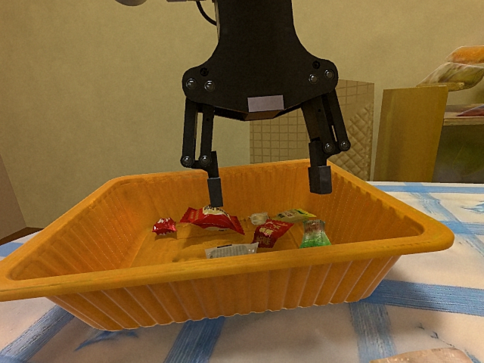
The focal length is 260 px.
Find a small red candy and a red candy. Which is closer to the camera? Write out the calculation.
Small red candy: pixel (160, 227), depth ≈ 29.7 cm
Red candy: pixel (271, 228), depth ≈ 26.5 cm
Depths: 26.5 < 29.7
Closer to the camera: red candy
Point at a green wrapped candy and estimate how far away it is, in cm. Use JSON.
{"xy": [312, 238], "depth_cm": 25.2}
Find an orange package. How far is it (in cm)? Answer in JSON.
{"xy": [463, 54], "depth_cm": 85.8}
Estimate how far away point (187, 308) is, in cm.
17.1
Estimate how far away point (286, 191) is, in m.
0.337
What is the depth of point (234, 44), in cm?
14.3
